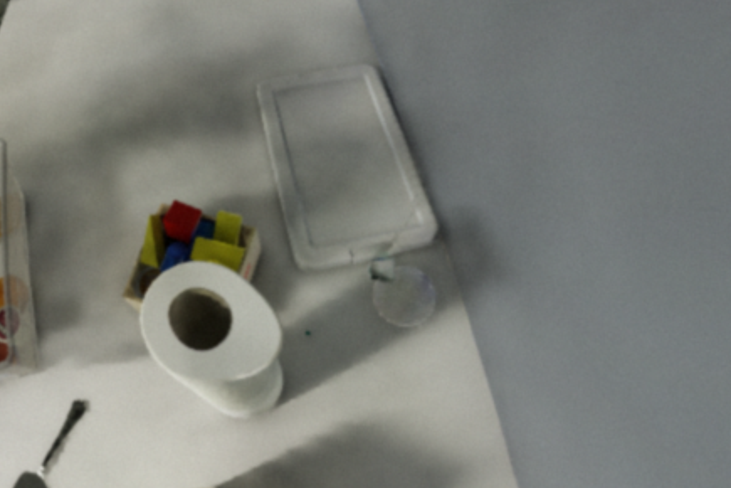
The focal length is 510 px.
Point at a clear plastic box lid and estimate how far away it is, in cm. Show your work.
Pixel: (316, 143)
Edge pixels: (275, 180), (409, 148)
Size in the image = √((409 - 275)² + (180 - 148)²) = 138 px
Actual size ≈ 20.1 cm
Distance = focal length · actual size / size in the image = 510 · 20.1 / 138 = 74.3 cm
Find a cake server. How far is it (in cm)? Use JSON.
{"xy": [27, 482], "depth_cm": 47.9}
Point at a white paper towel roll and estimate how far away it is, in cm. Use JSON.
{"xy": [229, 349], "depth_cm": 33.0}
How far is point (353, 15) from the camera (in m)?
0.896
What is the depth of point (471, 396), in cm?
60.3
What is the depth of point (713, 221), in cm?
23.9
